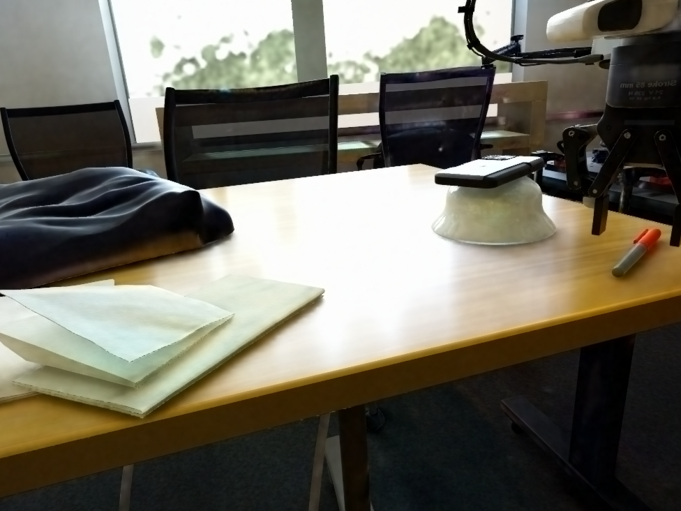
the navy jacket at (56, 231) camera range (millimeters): 527
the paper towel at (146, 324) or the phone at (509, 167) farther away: phone
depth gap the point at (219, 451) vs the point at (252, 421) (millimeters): 1013
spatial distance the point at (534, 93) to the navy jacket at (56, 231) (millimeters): 2088
